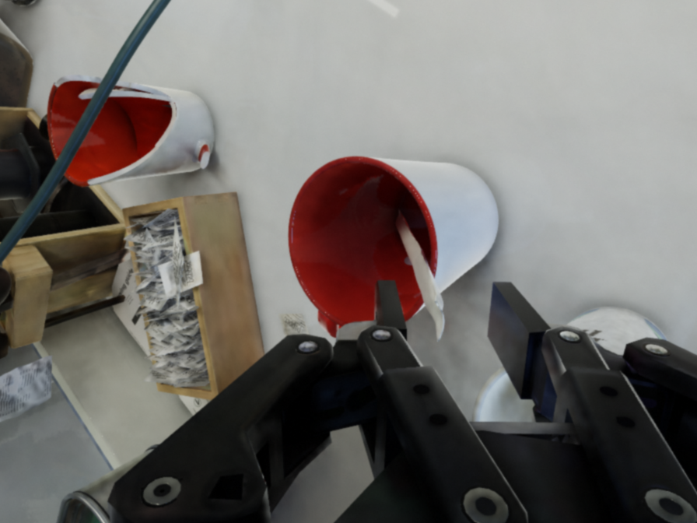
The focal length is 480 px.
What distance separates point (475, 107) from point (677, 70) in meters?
0.107

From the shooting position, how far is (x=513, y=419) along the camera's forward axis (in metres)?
0.246

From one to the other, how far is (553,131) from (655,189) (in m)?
0.063

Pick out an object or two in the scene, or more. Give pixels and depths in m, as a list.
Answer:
- stirrer [411,242]: 0.259 m
- mug [103,151]: 0.435 m

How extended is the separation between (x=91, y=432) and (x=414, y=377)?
0.518 metres

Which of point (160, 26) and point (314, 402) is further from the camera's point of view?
point (160, 26)

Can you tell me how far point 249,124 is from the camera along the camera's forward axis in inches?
16.57

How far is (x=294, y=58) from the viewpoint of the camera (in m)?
0.379

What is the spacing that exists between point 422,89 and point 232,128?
0.625 feet

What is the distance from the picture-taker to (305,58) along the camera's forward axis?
0.373 meters

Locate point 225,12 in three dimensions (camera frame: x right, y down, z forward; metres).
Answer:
(-0.106, -0.215, 0.411)

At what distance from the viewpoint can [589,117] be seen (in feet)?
0.885

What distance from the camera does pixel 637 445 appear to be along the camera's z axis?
79 mm

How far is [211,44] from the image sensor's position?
0.428 meters

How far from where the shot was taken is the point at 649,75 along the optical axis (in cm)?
25.0

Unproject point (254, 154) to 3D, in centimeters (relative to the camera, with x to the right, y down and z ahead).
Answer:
(-8.3, -9.5, 42.4)

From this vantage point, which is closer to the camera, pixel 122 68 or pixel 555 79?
pixel 555 79

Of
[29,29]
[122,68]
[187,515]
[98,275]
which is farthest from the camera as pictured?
[29,29]
